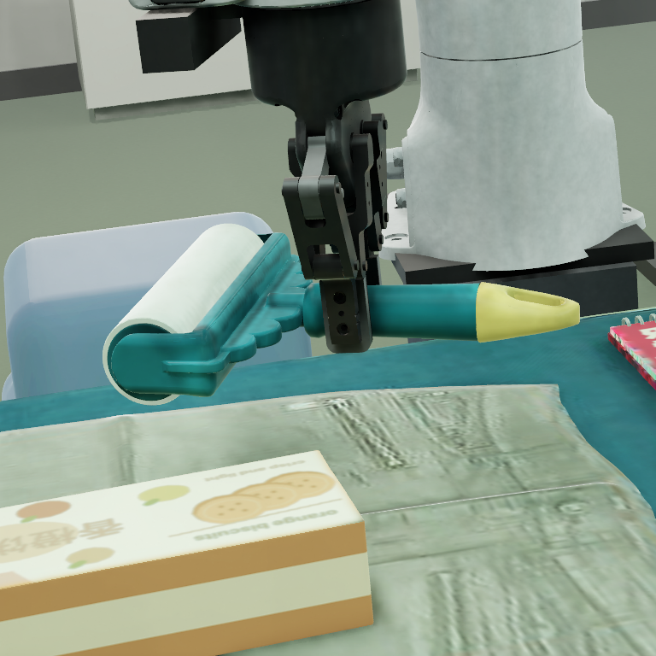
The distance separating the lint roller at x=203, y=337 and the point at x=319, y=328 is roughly 84 millimetres.
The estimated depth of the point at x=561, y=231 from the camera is 1391 millimetres.
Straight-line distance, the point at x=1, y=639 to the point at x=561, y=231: 623 millimetres.
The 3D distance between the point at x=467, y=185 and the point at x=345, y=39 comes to 447 millimetres.
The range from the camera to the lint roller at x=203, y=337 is 962 millimetres.
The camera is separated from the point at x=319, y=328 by 1026 millimetres.
